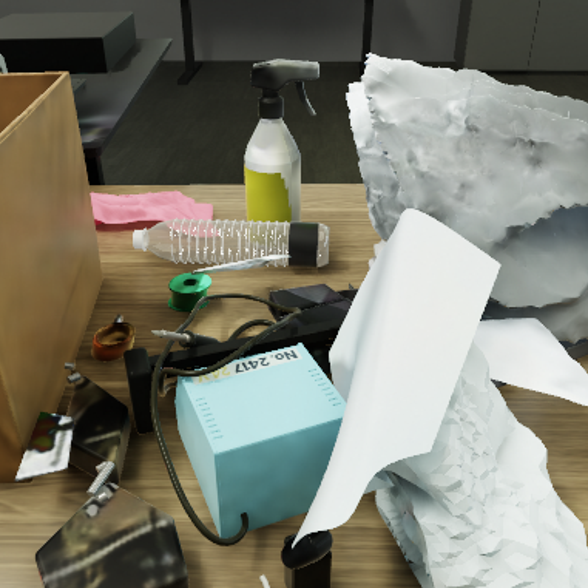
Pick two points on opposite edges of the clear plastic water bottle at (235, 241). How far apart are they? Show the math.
Real span: about 26.4 cm
Endpoints: (132, 238), (328, 245)
Apparent span = sqrt((328 - 132)^2 + (245 - 238)^2) = 196 px
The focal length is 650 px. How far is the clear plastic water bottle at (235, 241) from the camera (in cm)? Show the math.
Distance from the camera = focal length * real span / apparent span = 650 * 26.4 / 196 = 87.6 cm
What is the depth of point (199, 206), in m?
1.043
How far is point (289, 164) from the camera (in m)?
0.852
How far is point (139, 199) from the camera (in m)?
1.030
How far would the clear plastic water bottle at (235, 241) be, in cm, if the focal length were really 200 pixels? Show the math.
Distance from the camera = focal length * real span / apparent span = 200 * 26.4 / 196 = 26.9 cm
